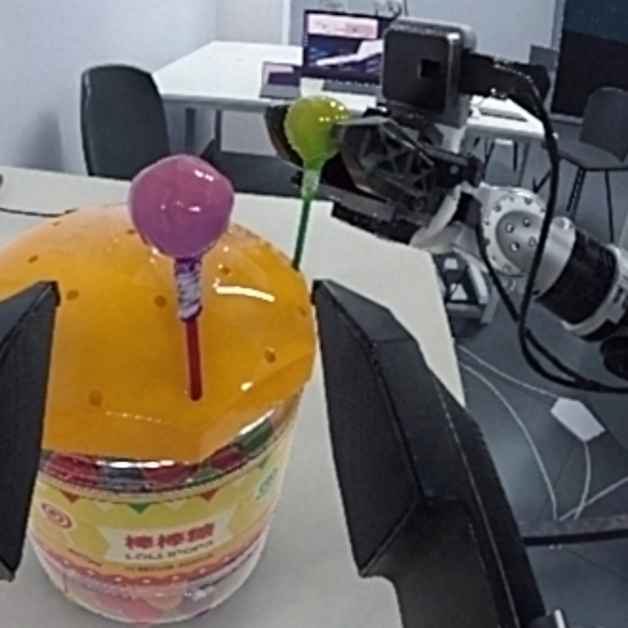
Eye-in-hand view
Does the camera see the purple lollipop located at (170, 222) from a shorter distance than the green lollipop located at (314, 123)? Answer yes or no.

Yes.

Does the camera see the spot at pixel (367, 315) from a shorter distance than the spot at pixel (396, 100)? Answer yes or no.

Yes.

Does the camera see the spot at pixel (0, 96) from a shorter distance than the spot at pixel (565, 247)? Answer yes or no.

No.

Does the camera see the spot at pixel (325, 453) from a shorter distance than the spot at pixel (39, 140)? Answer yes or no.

Yes.

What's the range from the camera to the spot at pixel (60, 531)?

Its depth is about 7.5 in.

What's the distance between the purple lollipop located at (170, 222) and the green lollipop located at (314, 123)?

Close to 3.5 in.

